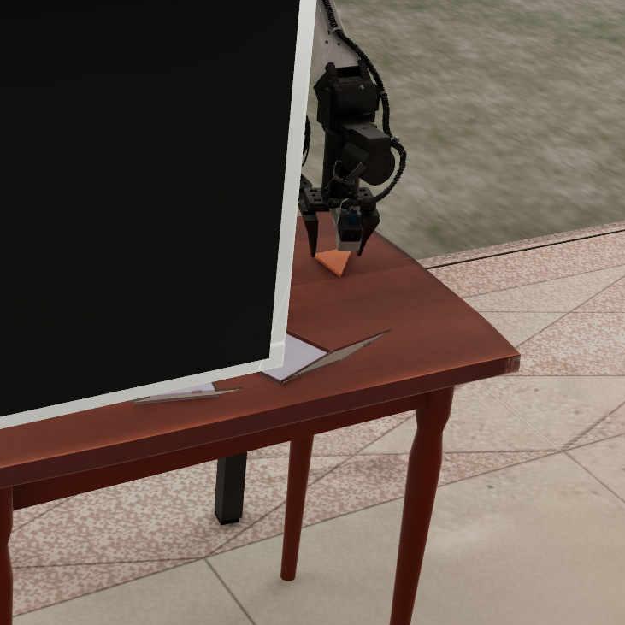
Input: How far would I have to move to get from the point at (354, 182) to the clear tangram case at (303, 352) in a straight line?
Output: Approximately 0.31 m.
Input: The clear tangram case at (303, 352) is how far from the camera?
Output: Approximately 1.92 m.
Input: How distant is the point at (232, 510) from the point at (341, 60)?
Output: Approximately 1.00 m.
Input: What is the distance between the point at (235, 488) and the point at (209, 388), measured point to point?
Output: Approximately 0.86 m.
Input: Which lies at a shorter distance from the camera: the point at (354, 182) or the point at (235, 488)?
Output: The point at (354, 182).
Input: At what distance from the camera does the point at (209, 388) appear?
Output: Approximately 1.82 m.
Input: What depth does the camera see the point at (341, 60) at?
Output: Approximately 2.03 m.
